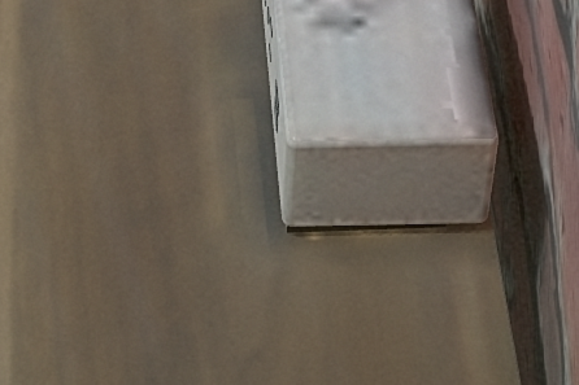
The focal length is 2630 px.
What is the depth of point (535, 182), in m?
0.943
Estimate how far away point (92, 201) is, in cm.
92.8
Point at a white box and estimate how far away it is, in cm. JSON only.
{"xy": [409, 91], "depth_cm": 90.0}
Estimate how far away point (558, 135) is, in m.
0.887
